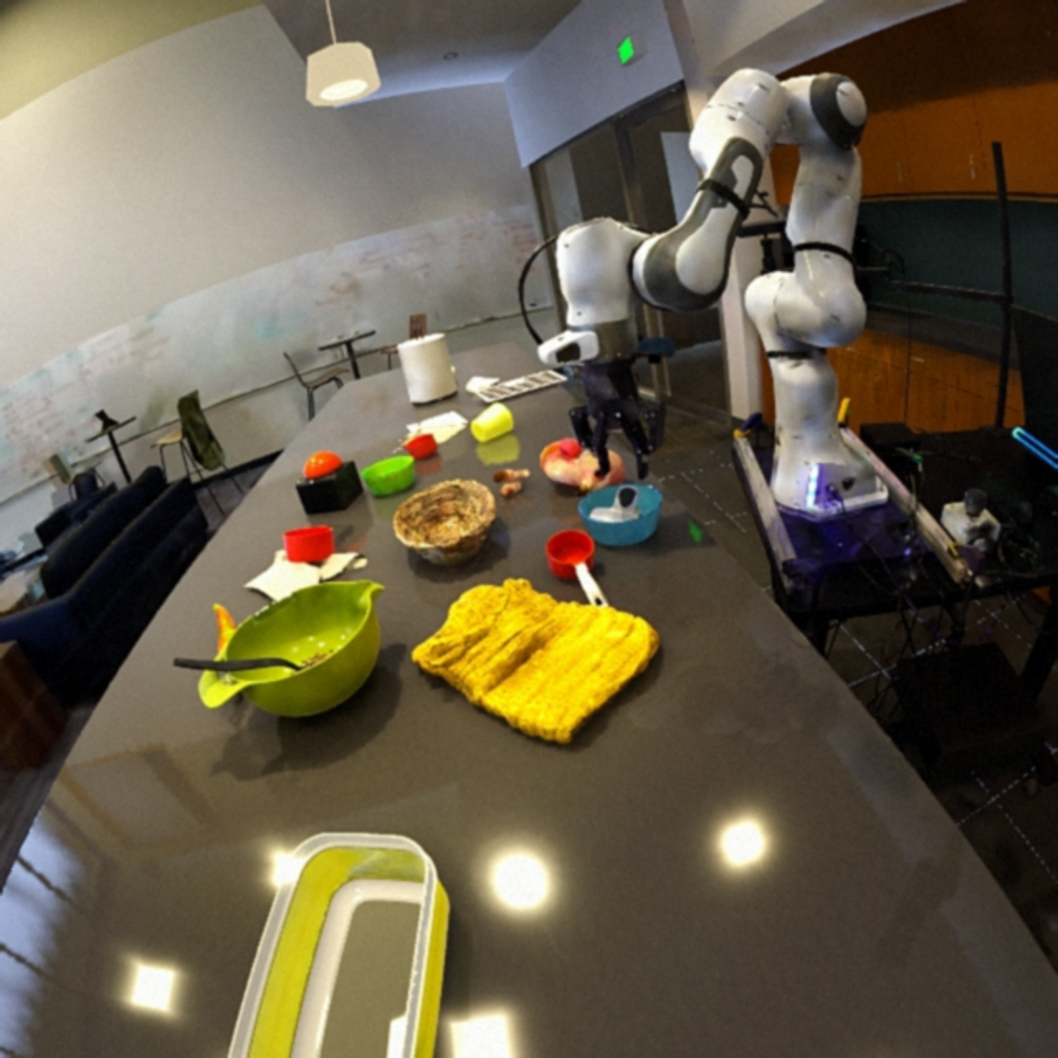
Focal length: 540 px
How far is the green mixing bowl at [318, 629] from me, looking through this camera?
A: 64.9 cm
B: 129.5 cm
C: 32.5 cm
A
Could you tell me the width of the paper towel roll at [422, 377]?
A: 32.2 cm
B: 16.5 cm
B
Which one is farther, camera-wise: the yellow knitted cloth at [569, 662] or the black-and-white checkered board at [495, 390]?
A: the yellow knitted cloth
B: the black-and-white checkered board
B
